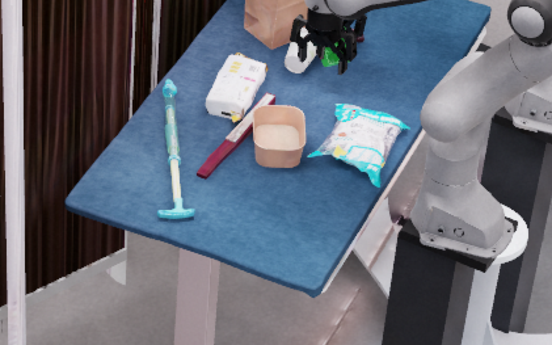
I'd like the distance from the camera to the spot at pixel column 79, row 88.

Seen from the camera, the spot at pixel column 79, row 88 lies at a depth of 15.1ft.

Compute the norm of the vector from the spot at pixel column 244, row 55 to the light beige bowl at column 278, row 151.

The Euclidean distance from the spot at pixel column 244, row 55 to the light beige bowl at column 278, row 151 measures 1.3ft.

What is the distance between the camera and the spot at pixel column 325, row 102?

Along the camera's viewing axis, the spot at pixel column 325, row 102 is 15.1ft out.

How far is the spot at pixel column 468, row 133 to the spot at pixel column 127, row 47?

The straight-line distance between the spot at pixel column 468, row 133 and the spot at pixel column 127, row 47 is 3.1ft.

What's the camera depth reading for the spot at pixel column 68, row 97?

The spot at pixel column 68, row 97 lies at roughly 15.1ft from the camera.

